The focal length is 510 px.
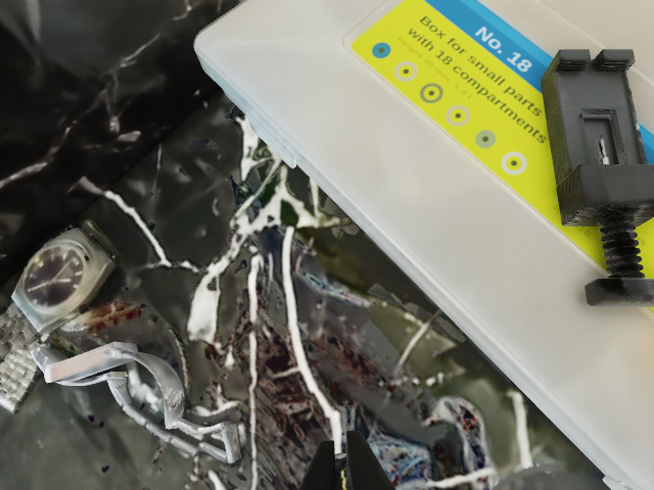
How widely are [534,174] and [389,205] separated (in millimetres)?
50

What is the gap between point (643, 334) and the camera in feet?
0.503

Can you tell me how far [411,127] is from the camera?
6.96 inches

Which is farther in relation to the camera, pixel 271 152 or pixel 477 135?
pixel 271 152

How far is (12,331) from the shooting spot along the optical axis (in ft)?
0.753

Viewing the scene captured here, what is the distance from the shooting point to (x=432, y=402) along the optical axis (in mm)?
203

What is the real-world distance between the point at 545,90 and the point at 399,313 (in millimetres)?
101

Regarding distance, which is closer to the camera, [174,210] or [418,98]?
[418,98]

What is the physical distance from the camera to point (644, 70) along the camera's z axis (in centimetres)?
18.2

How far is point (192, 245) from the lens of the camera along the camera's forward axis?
233 millimetres

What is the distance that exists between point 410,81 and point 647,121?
82 mm

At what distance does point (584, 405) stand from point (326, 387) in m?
0.097

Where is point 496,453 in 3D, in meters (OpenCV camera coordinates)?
(0.065, 0.080, 0.196)

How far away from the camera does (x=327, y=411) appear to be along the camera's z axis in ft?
0.680

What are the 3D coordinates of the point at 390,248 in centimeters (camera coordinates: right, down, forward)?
(2.2, 0.1, 17.3)

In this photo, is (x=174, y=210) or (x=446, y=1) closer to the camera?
(x=446, y=1)

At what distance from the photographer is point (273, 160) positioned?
23.9cm
